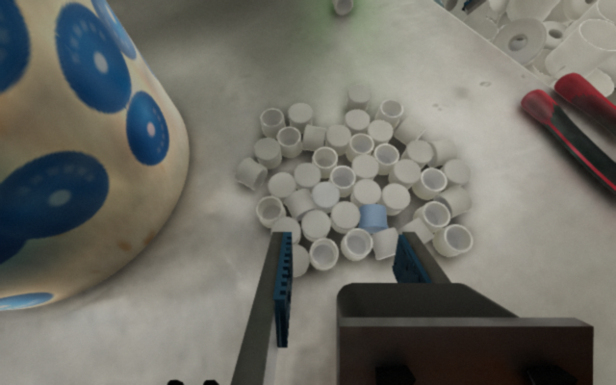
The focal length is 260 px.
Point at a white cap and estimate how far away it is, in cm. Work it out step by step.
Location: (517, 27)
Endpoints: (506, 25), (541, 51)
Apparent size = √((541 − 506)² + (51 − 25)²) = 44 px
True size ≈ 5.5 cm
Depth = focal length × true size ÷ apparent size = 260 × 5.5 ÷ 44 = 32.5 cm
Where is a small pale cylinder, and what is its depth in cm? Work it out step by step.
Location: (330, 196)
Endpoints: (312, 187), (335, 203)
Apparent size = √((335 − 312)² + (203 − 187)²) = 28 px
True size ≈ 2.0 cm
Depth = focal length × true size ÷ apparent size = 260 × 2.0 ÷ 28 = 18.6 cm
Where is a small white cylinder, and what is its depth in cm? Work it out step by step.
Location: (365, 187)
Endpoints: (350, 196), (380, 188)
Apparent size = √((380 − 350)² + (196 − 188)²) = 31 px
True size ≈ 2.2 cm
Depth = focal length × true size ÷ apparent size = 260 × 2.2 ÷ 31 = 18.5 cm
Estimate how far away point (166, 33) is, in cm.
27.3
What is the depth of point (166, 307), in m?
0.18
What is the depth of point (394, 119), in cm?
21.5
